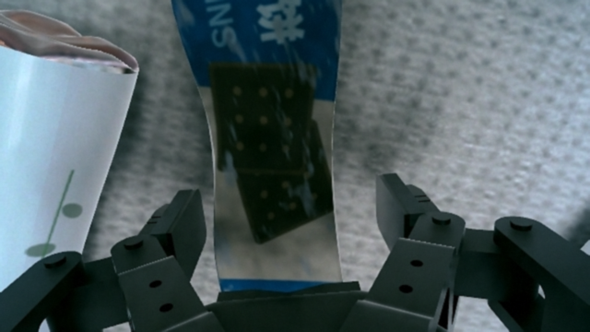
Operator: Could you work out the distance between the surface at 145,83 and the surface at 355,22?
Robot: ~3.5 in.
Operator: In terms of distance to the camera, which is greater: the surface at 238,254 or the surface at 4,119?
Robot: The surface at 238,254.
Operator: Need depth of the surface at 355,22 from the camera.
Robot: ~6.2 in.
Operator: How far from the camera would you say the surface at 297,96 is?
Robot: ~4.6 in.
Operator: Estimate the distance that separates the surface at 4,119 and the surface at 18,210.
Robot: ~1.1 in.
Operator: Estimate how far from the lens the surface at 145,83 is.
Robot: ~6.4 in.
